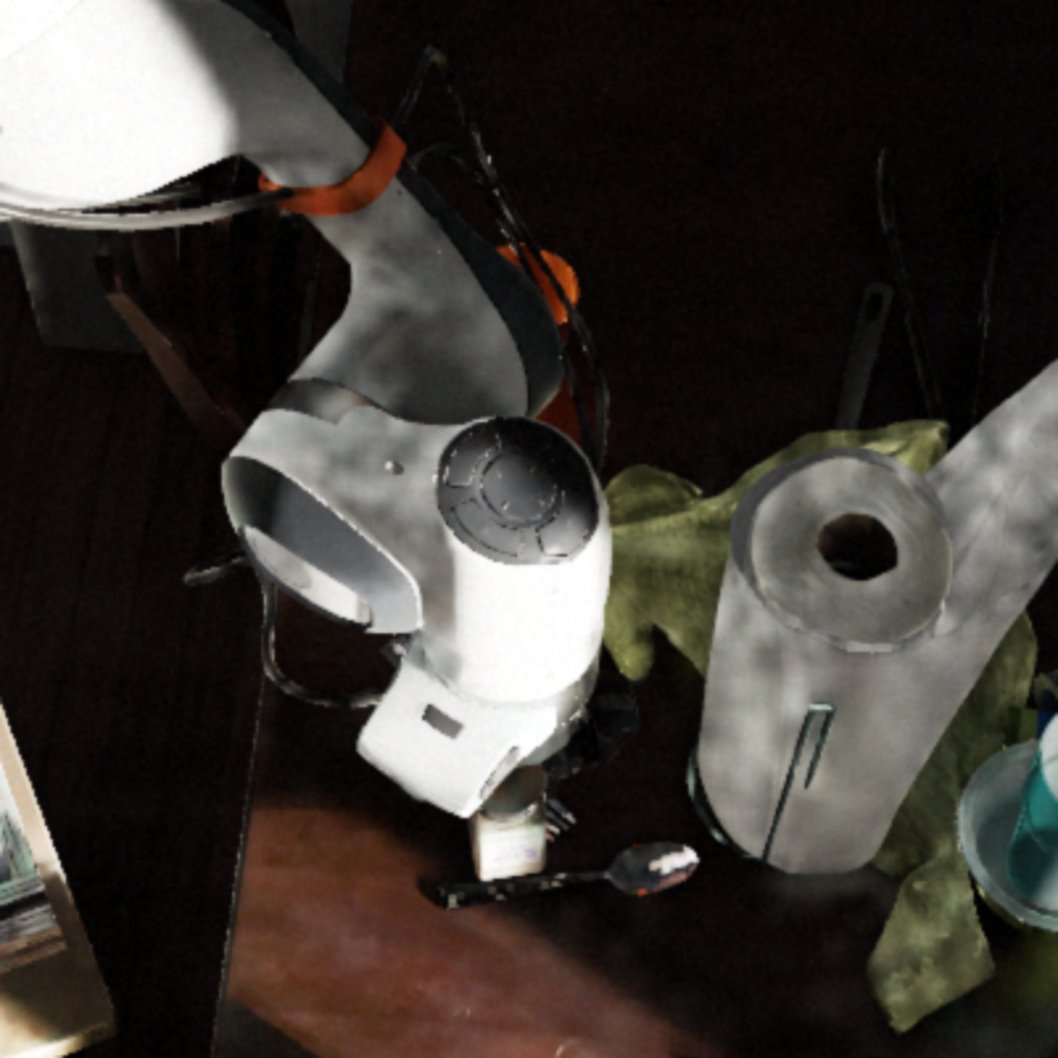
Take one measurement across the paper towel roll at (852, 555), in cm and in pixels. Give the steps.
True span ~ 16.3 cm
Endpoints: (748, 490), (997, 647)
Span in the image = sqrt((997 - 748)**2 + (647 - 490)**2) = 294 px
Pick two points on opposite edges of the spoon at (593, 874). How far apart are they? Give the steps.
True span ~ 16.0 cm
Endpoints: (441, 894), (696, 862)
Span in the image = sqrt((696 - 441)**2 + (894 - 862)**2) = 257 px
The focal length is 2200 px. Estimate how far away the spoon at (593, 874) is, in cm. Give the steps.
Distance = focal length * true span / span in the image = 2200 * 16.0 / 257 = 137.0 cm
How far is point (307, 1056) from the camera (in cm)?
132.1
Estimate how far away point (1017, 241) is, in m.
1.684
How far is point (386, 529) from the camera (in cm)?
95.3
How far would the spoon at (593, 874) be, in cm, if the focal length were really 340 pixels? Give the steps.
Distance = focal length * true span / span in the image = 340 * 16.0 / 257 = 21.2 cm
